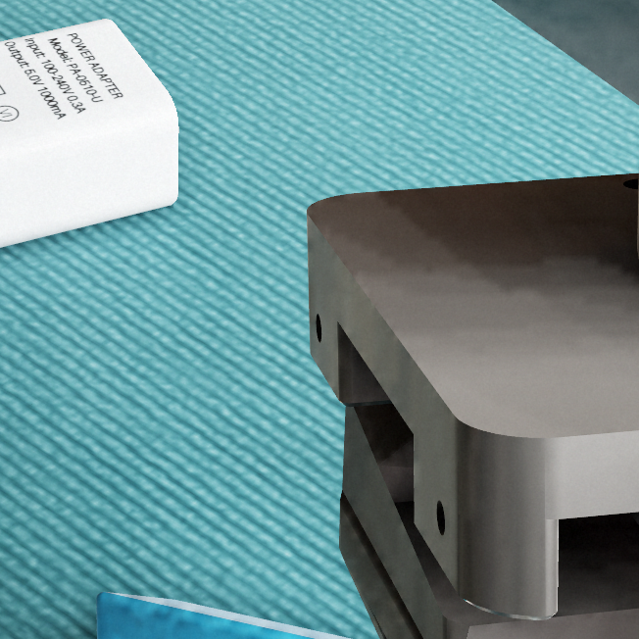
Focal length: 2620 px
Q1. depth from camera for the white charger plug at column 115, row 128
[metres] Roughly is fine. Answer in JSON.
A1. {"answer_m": 0.38}

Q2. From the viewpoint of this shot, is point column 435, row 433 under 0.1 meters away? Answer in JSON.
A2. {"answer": false}

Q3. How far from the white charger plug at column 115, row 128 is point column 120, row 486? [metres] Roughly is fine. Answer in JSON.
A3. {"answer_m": 0.06}

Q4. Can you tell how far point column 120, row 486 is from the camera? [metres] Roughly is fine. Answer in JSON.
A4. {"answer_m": 0.35}

